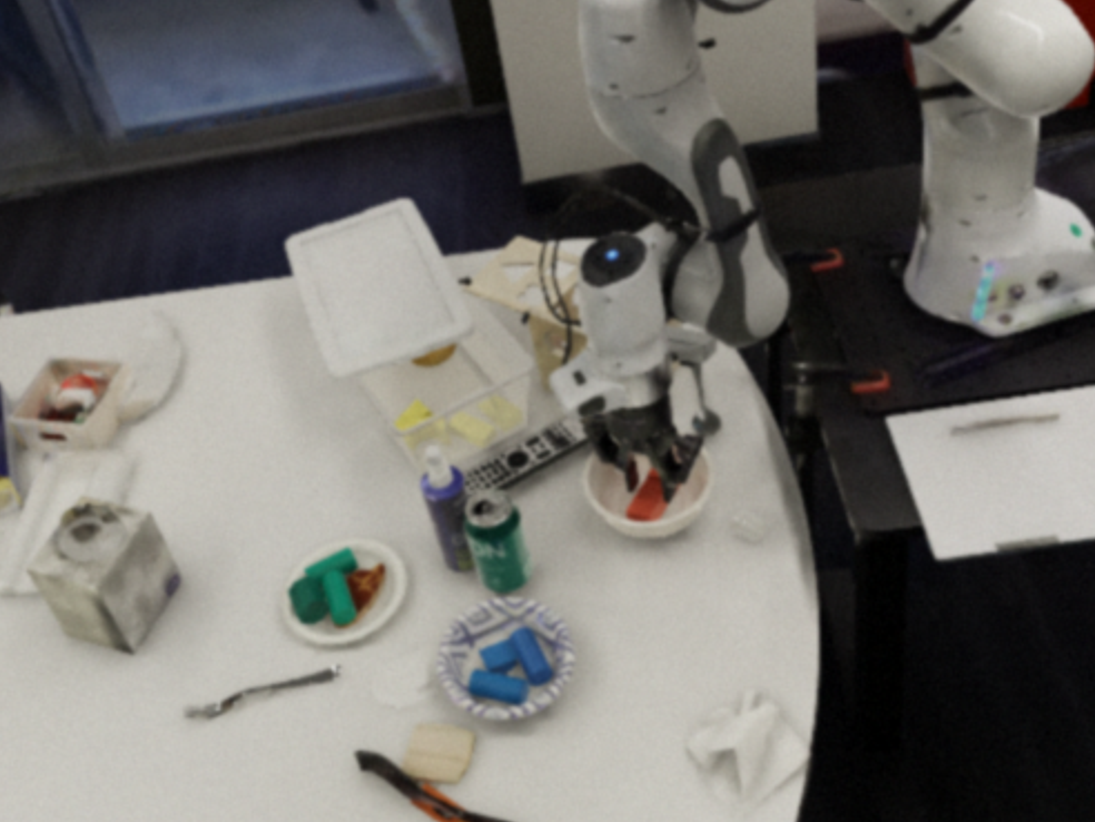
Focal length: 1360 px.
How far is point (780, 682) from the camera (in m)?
1.426
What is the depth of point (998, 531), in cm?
133.7
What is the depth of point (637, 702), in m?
1.443
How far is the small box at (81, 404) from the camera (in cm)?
192.1
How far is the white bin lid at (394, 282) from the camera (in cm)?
186.2
